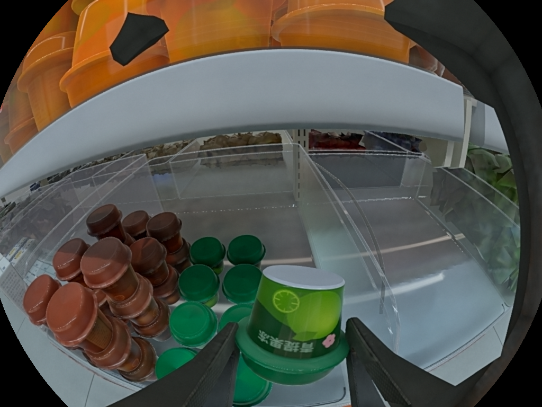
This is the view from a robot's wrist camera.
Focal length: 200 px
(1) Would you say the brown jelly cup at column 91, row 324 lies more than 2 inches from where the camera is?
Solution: Yep.
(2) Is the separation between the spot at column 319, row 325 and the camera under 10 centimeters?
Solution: Yep.
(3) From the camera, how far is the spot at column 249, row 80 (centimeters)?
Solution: 4.1 centimeters.
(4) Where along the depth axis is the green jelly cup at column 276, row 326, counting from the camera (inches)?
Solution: 2.7 inches.
